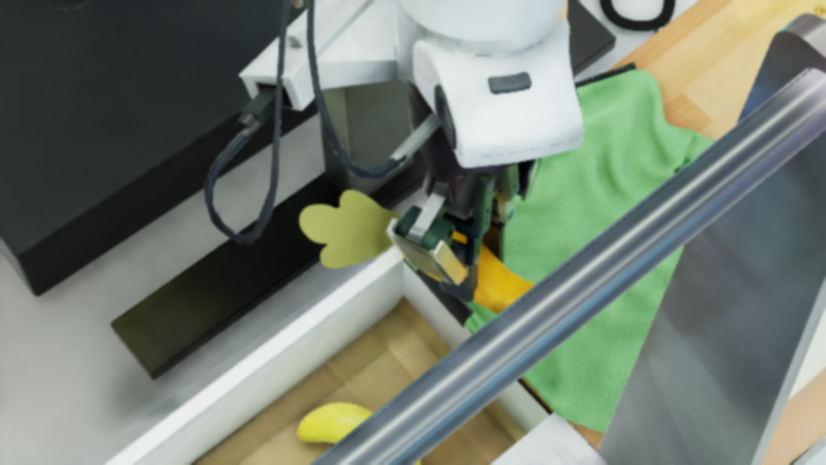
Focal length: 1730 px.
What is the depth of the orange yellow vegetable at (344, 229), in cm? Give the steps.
True size: about 5.1 cm
Edge pixels: (315, 242), (392, 210)
Size in the image = sqrt((392 - 315)^2 + (242 - 210)^2) = 83 px
Distance from the camera = focal length * true size / size in the image = 1730 * 5.1 / 83 = 106.3 cm
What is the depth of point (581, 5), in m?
1.877
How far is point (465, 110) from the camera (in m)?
0.840
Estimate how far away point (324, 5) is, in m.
0.939
